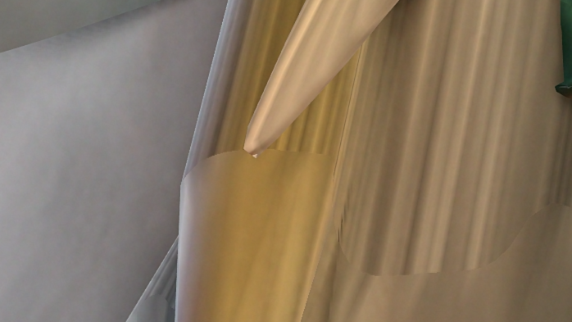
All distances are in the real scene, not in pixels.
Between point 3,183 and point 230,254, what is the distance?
11.1 cm

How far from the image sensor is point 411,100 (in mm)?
1163

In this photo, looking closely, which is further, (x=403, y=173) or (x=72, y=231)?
(x=72, y=231)

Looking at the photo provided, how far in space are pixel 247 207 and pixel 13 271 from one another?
0.118 meters

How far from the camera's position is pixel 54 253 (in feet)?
4.276

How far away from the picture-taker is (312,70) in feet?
3.596

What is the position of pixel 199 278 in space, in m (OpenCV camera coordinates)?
(-0.032, 0.043, 1.237)

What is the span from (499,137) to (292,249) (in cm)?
9.2

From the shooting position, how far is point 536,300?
3.950 ft

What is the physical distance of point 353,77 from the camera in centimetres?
121.4

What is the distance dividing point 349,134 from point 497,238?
0.064m

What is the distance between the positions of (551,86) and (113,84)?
0.598ft

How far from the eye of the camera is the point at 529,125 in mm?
1187

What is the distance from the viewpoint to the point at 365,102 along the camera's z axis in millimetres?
1179

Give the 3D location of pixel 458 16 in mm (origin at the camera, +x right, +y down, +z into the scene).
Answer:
(59, -50, 1165)

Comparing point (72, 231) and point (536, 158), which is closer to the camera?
point (536, 158)

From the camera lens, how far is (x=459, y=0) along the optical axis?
1.165 metres

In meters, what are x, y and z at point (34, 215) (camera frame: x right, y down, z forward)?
(-0.096, 0.021, 1.298)

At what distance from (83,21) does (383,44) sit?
0.466ft

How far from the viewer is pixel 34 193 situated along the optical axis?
1.296m
